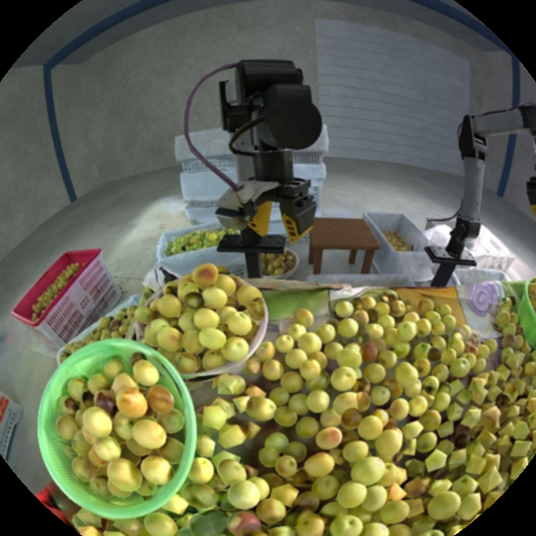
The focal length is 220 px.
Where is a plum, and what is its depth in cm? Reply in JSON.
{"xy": [212, 296], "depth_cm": 33.9}
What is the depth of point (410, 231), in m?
1.068
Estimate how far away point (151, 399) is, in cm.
21.8
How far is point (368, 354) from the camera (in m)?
0.336
